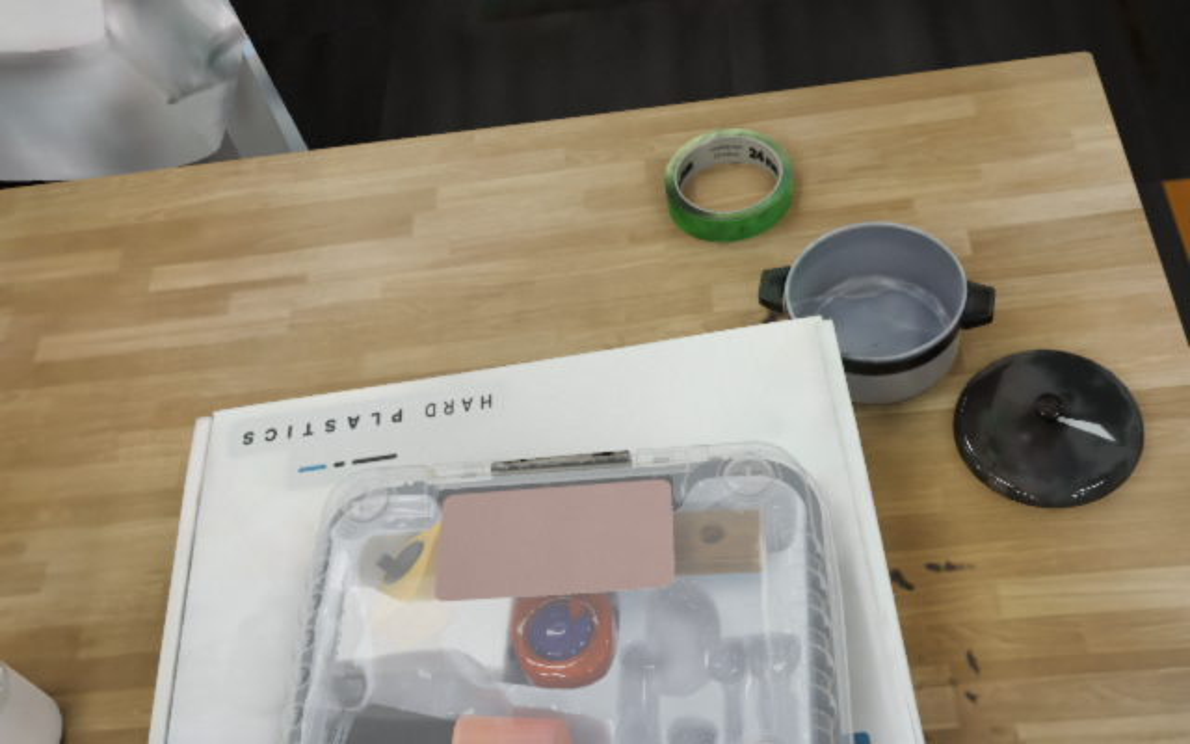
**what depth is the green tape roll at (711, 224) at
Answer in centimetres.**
Around 104.8 cm.

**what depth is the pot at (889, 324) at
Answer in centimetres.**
Around 98.3 cm.

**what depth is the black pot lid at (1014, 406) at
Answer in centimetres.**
Around 91.1 cm.

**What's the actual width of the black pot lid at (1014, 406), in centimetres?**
About 12.2 cm.

